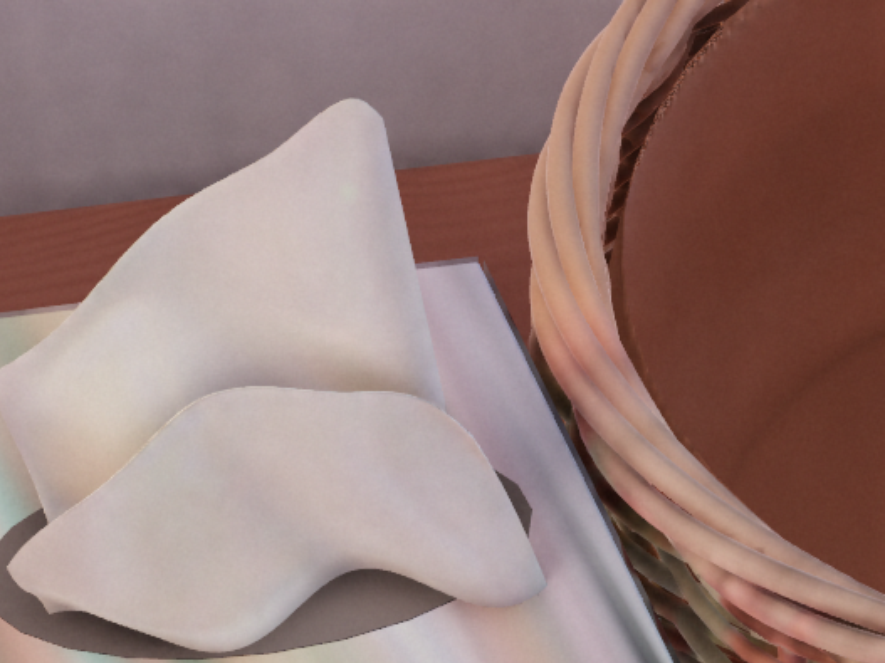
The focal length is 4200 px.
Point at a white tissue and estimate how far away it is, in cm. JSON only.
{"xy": [224, 344], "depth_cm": 58.3}
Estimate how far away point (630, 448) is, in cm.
60.7
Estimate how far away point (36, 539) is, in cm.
57.8
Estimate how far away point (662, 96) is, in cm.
68.0
